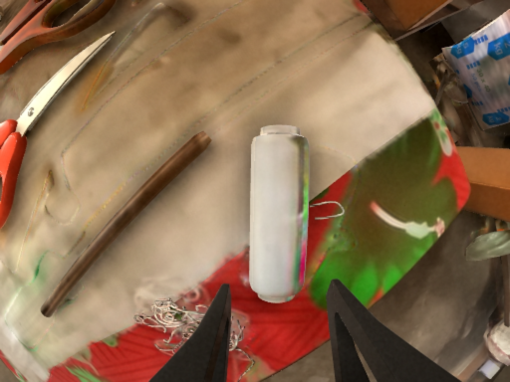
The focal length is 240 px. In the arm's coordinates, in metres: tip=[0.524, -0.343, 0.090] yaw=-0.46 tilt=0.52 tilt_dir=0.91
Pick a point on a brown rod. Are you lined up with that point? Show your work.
Brown rod: pixel (109, 236)
Where the gripper would land: (275, 281)
Error right in the image ≈ -0.083 m
Error up in the image ≈ 0.025 m
Image right, in the arm's axes = (cos(yaw), sin(yaw)) = (cos(-0.46), sin(-0.46)) = (0.896, -0.444)
Image up, in the arm's axes = (-sin(yaw), cos(yaw)) = (0.444, 0.896)
Move = error right · image right + error up · image up = -0.083 · (0.896, -0.444) + 0.025 · (0.444, 0.896) = (-0.063, 0.059) m
Goal = tip + move = (0.524, -0.343) + (-0.063, 0.059) = (0.461, -0.284) m
Length of the move = √((-0.063)² + 0.059²) = 0.086 m
Lined up (within 0.02 m)? 0.086 ≥ 0.02, so no
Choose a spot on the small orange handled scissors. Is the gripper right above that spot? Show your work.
Small orange handled scissors: pixel (45, 95)
Where the gripper would land: (275, 281)
Error right in the image ≈ -0.134 m
Error up in the image ≈ 0.102 m
Image right, in the arm's axes = (cos(yaw), sin(yaw)) = (cos(-0.46), sin(-0.46)) = (0.896, -0.444)
Image up, in the arm's axes = (-sin(yaw), cos(yaw)) = (0.444, 0.896)
Move = error right · image right + error up · image up = -0.134 · (0.896, -0.444) + 0.102 · (0.444, 0.896) = (-0.075, 0.151) m
Goal = tip + move = (0.524, -0.343) + (-0.075, 0.151) = (0.449, -0.192) m
Length of the move = √((-0.075)² + 0.151²) = 0.169 m
Lined up (within 0.02 m)? 0.169 ≥ 0.02, so no
